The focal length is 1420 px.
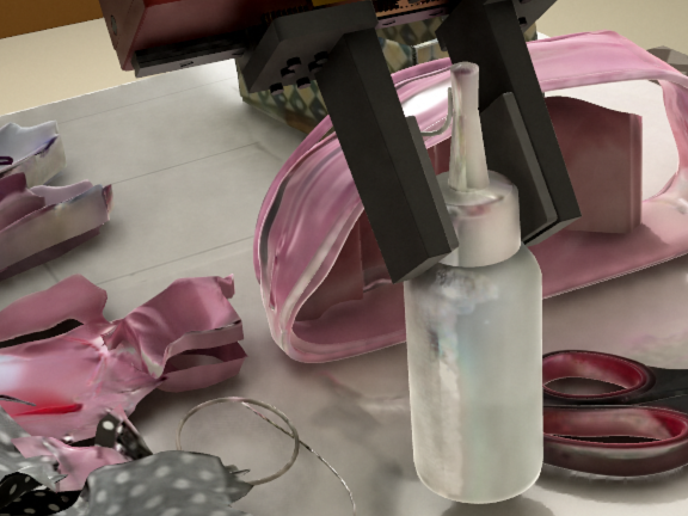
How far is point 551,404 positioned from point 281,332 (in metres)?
0.10

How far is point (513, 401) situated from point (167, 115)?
1.239 ft

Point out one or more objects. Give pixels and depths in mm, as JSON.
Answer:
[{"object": "glue bottle", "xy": [491, 423], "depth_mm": 386}, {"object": "scrap", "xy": [163, 489], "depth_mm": 389}]

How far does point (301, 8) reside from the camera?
0.37 meters

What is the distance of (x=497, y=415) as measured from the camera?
38.5 centimetres

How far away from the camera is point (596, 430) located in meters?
0.44

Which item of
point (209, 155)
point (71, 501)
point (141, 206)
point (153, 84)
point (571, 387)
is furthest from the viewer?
point (153, 84)

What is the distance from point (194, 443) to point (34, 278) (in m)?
0.14

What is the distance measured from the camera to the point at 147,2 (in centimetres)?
34.1

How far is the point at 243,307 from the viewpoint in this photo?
1.768 feet

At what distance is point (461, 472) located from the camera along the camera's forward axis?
1.295 feet

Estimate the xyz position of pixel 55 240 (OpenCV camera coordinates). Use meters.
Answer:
(-0.118, -0.007, 0.580)

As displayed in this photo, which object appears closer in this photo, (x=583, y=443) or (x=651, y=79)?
(x=583, y=443)

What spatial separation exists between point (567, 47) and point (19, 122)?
33.6 cm

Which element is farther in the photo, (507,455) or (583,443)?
(583,443)

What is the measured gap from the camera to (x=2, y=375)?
1.634 feet

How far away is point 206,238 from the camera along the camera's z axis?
23.36 inches

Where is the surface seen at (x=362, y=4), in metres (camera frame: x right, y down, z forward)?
(0.005, -0.065, 0.361)
